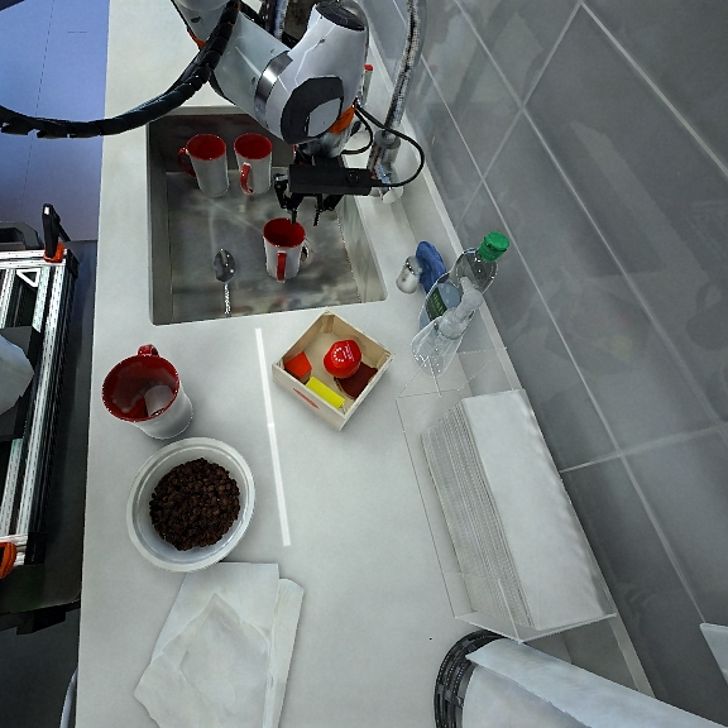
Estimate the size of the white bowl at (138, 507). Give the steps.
Physical size ≈ 15.4 cm
Edges: (146, 461), (233, 548)
Size in pixels = √((233 − 146)² + (548 − 461)²) = 123 px
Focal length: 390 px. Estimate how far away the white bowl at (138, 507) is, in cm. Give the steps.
Distance from the camera = focal length × physical size ÷ size in pixels = 390 × 15.4 ÷ 123 = 48.8 cm
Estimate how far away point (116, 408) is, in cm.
48.4
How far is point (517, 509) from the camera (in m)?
0.414
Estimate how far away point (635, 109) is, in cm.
34.8
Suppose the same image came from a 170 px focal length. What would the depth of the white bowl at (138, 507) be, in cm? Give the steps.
Distance from the camera = focal length × physical size ÷ size in pixels = 170 × 15.4 ÷ 123 = 21.3 cm
